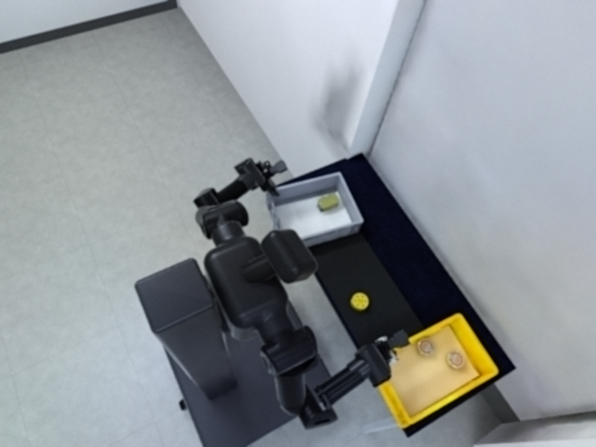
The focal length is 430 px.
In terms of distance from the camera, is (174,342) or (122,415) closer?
(174,342)

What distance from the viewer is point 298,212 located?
2.169 meters

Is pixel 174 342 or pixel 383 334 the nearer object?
pixel 174 342

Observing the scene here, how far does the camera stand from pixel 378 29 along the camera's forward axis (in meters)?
1.702

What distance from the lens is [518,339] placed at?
1.901 meters

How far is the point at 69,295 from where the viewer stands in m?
2.656

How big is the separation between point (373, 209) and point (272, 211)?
1.760 ft

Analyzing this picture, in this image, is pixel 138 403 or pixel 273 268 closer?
pixel 273 268

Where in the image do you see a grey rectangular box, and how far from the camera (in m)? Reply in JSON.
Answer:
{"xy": [335, 179], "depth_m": 2.206}

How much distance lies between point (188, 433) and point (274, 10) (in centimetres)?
236.5

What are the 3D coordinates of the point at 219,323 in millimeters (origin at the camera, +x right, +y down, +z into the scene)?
(-218, 277, 1201)

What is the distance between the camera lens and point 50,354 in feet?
8.161

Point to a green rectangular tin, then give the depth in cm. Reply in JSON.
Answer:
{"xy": [323, 202], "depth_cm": 215.5}

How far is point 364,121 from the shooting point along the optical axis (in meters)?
2.131

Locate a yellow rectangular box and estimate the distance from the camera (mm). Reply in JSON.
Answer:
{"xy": [478, 358], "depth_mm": 1861}

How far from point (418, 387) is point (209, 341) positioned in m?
0.992

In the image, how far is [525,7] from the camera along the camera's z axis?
1260 mm

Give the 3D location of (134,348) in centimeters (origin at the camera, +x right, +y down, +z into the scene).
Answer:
(-95.6, 73.2, 253.9)

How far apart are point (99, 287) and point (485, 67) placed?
7.934ft

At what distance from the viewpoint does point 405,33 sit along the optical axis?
5.656 feet
